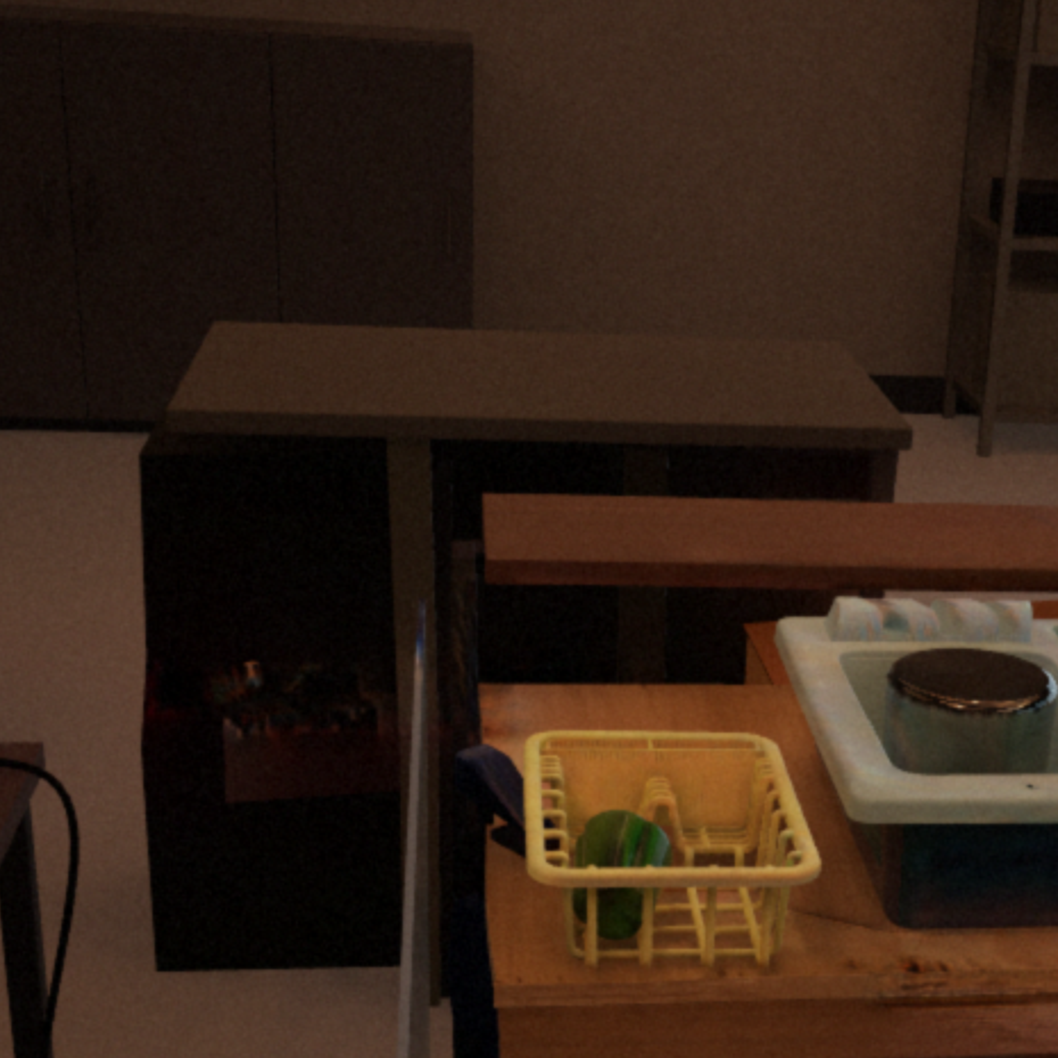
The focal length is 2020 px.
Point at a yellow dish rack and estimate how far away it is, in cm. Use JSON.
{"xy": [679, 777], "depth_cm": 104.3}
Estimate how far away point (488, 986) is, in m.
1.08
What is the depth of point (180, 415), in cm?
201.4
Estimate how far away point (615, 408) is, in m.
2.14
